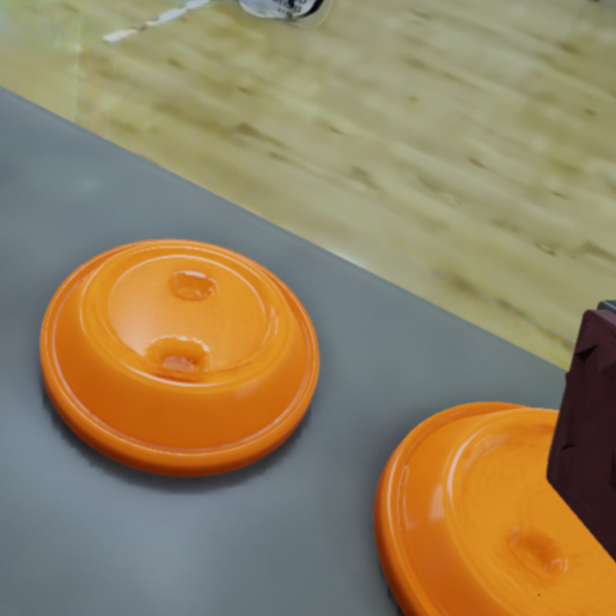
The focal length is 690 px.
Query: Find the depth of the surface at 609,607.
Result: 7.2 inches
Query: Ranking the surface at 390,561 and the surface at 609,487 by distance from the camera, which comes out farther?
Result: The surface at 390,561
Query: In this picture, how far from the camera is the surface at 554,464?
Result: 3.3 inches
Query: What's the range from the camera to the surface at 81,440?
Result: 7.6 inches
Query: Distance of the surface at 199,485 from the lens?
Result: 7.7 inches
